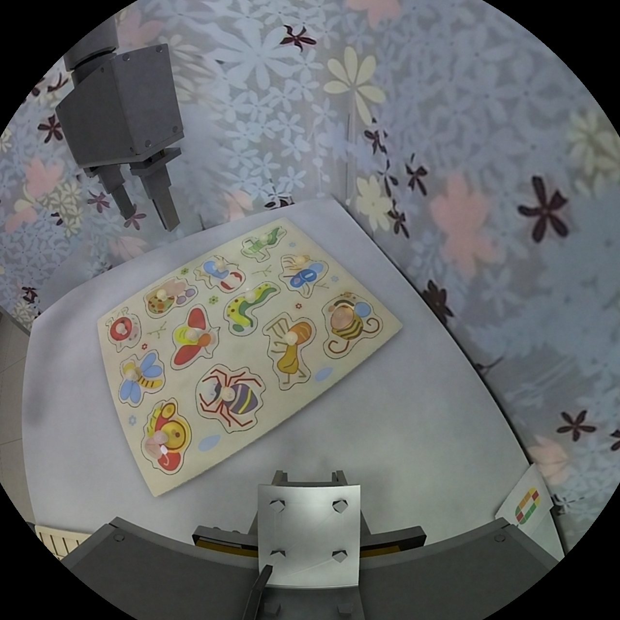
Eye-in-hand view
The wooden puzzle board at pixel 198,458 sits 16.5 cm from the camera.
The left-right offset of the wooden puzzle board at pixel 198,458 with respect to the end effector is 9.4 cm to the left.
Depth-wise, along the approach, the white pattern card lies in front of the fingers by 1.9 cm.
Before approaching the white pattern card, the arm must first move 23.1 cm to the right and 7.8 cm down.
